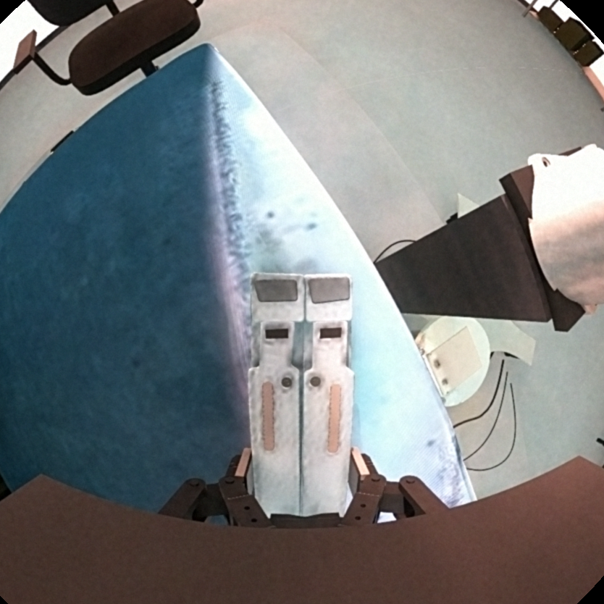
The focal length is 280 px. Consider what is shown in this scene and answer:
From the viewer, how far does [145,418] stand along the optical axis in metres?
0.20

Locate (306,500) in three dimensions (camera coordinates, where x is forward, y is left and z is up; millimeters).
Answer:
(155, -4, -131)

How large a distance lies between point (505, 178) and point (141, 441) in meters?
0.42

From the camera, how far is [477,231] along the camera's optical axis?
28.0 centimetres

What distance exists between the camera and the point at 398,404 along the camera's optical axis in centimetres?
21.0

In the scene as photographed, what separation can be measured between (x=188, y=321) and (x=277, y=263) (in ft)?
0.27

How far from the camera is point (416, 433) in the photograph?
0.688 ft

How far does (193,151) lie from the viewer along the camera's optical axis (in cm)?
20.9

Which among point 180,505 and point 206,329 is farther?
point 206,329

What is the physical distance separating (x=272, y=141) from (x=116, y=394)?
0.847 feet

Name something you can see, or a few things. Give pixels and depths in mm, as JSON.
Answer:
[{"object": "folded laptop stand", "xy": [319, 358], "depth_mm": 156}, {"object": "office chair", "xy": [155, 36], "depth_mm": 500}]

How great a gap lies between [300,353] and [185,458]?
0.15 metres

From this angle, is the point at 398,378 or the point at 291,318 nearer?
the point at 291,318

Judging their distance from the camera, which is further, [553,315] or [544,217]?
[553,315]

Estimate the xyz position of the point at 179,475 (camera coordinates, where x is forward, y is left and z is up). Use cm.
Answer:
(20.4, 11.0, -15.6)

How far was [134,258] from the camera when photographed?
0.676ft

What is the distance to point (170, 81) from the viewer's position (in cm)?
20.9

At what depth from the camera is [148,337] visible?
205 mm
